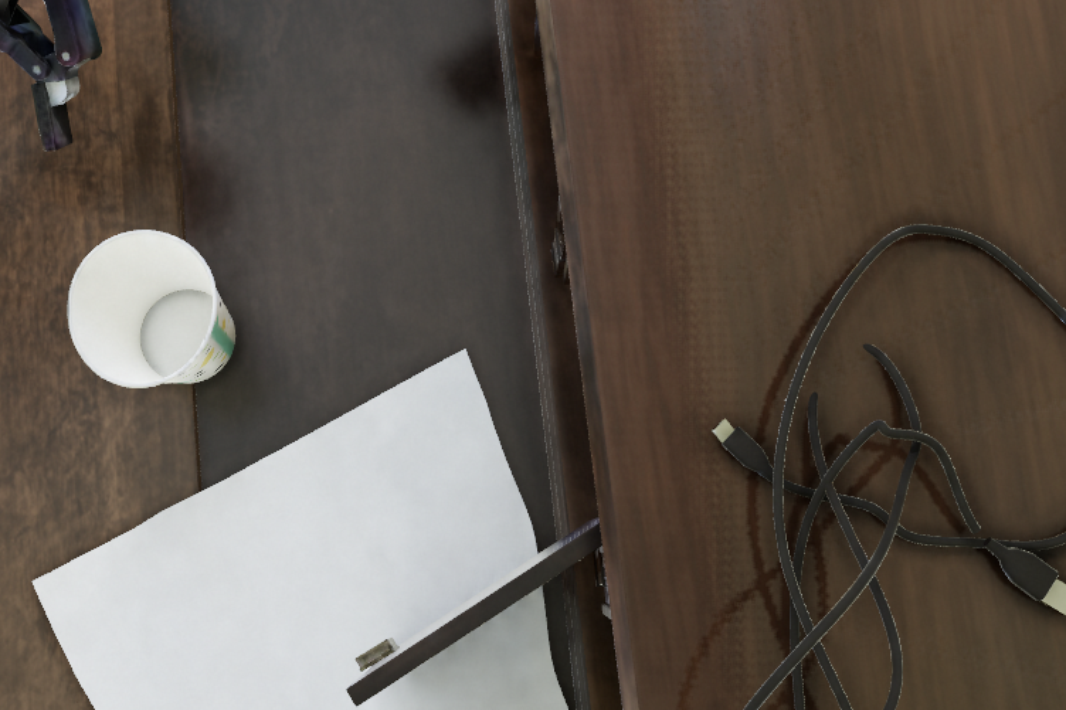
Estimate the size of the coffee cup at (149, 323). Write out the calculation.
Actual size ≈ 9.2 cm
Edges: (111, 238), (176, 382)
Size in pixels = √((176 − 111)² + (382 − 238)²) = 158 px
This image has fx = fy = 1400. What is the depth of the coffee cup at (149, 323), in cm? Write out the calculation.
Distance from the camera = focal length × actual size / size in pixels = 1400 × 9.2 / 158 = 81.5 cm
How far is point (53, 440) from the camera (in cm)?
89.7
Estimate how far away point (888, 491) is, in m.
0.628
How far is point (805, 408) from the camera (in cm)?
63.7
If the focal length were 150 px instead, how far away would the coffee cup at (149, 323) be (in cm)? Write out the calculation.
Distance from the camera = focal length × actual size / size in pixels = 150 × 9.2 / 158 = 8.7 cm
